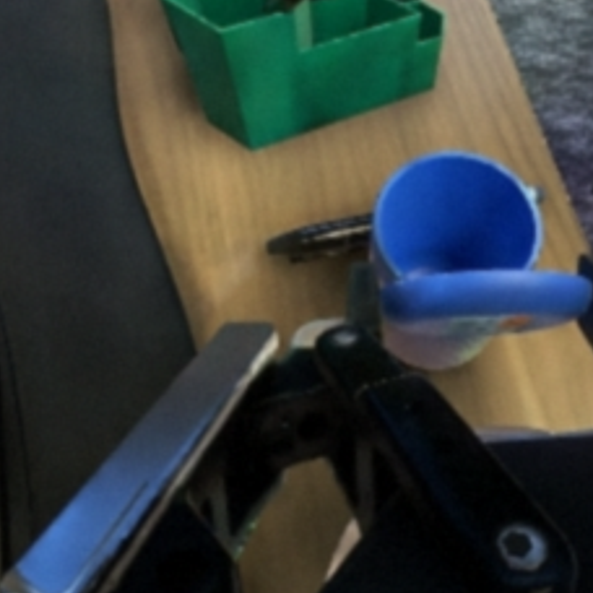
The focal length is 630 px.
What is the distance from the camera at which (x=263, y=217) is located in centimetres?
30.6

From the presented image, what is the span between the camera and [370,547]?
83 millimetres

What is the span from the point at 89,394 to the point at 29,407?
1.9 centimetres

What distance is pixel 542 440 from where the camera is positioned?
95mm

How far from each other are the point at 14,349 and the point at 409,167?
162mm

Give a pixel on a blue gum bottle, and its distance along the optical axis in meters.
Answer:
[459,201], 0.234 meters

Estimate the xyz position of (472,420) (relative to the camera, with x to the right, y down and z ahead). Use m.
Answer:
(0.076, 0.050, 0.266)

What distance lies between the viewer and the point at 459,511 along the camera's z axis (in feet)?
0.251

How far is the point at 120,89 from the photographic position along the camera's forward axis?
13.28 inches

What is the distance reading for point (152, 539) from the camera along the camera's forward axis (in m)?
0.084

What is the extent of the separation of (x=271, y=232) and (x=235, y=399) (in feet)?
0.658

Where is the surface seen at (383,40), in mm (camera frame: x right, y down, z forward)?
(40, -118, 273)

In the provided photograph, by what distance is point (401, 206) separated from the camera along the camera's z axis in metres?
0.229

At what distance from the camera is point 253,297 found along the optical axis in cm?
29.3
